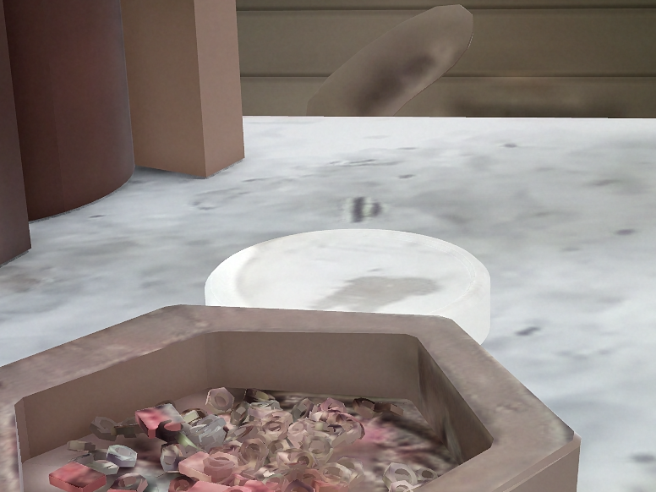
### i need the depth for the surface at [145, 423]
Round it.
approximately 26 centimetres

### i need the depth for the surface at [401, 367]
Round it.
approximately 28 centimetres

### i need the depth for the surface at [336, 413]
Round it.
approximately 27 centimetres

